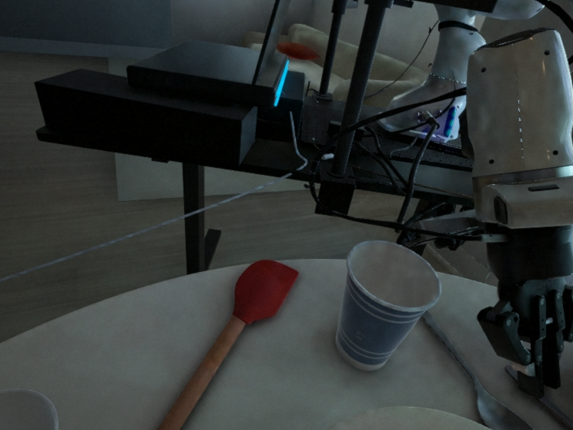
[request] Estimate the true distance between the spatula located at [277, 279] and the point at [185, 172]. In cm, please. Return JSON.
[reply] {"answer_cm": 69.2}
[request] Estimate the distance that separates the grey spoon located at [494, 409] and the point at [440, 76]. In cm, please. Return JSON.
[reply] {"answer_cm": 75.2}
[request] Tell me the distance between the camera and the spatula located at [277, 279]. In cm, please. Return JSON.
[reply] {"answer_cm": 43.7}
[request] Which sits further from the lens, the point at [380, 239] or the point at [543, 303]? Return JSON.
[reply] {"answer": "point at [380, 239]"}
[request] Work out whether the grey spoon located at [494, 409] or the point at [447, 270] is the more distant one. Return JSON.
[reply] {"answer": "point at [447, 270]"}
[request] What's the as-the-crow-flies distance from the point at [380, 239] to the point at [543, 303]? In cm, please. Return JSON.
[reply] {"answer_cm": 157.1}
[request] What's the 3D distance the point at [18, 251] to the point at [447, 270]? In cm, please. Return JSON.
[reply] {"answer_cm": 196.4}
[request] i need the depth for the point at [440, 76]
In cm, please. Return JSON.
[reply] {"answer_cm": 84.0}
